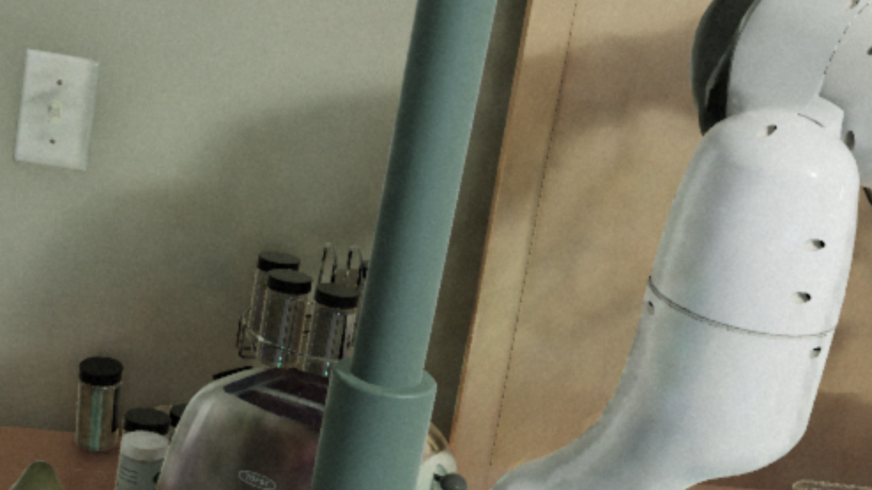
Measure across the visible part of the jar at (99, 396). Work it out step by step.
Physical span ≈ 9.8 cm
Opposite edges: (97, 450), (101, 357)
Span in pixels = √((101 − 97)² + (450 − 357)²) = 93 px
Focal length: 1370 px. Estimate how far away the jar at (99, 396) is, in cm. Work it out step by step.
Distance from the camera = focal length × physical span ÷ span in pixels = 1370 × 9.8 ÷ 93 = 144.4 cm
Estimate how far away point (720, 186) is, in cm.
73.5
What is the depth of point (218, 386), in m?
1.18
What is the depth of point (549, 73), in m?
1.41
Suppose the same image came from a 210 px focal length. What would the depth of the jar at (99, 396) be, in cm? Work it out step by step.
Distance from the camera = focal length × physical span ÷ span in pixels = 210 × 9.8 ÷ 93 = 22.1 cm
